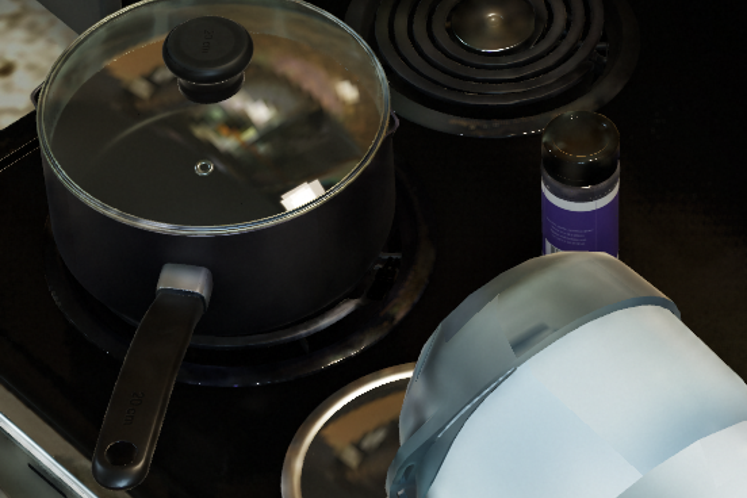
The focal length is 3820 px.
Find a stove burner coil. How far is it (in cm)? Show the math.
Pixel: (489, 34)
Opposite edges: (379, 48), (601, 1)
Span in pixels = √((601 - 379)² + (48 - 1)²) = 227 px
Real span ≈ 14.5 cm
Depth = focal length · real span / span in pixels = 3820 · 14.5 / 227 = 244.0 cm
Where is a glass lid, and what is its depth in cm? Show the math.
Pixel: (142, 114)
Opposite edges: (36, 121), (389, 99)
Span in pixels = √((389 - 36)² + (121 - 99)²) = 354 px
Real span ≈ 20.4 cm
Depth = focal length · real span / span in pixels = 3820 · 20.4 / 354 = 220.1 cm
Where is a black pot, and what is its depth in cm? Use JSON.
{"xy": [127, 259], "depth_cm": 217.0}
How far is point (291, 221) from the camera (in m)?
2.15
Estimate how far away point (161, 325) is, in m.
2.11
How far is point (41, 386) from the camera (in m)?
2.20
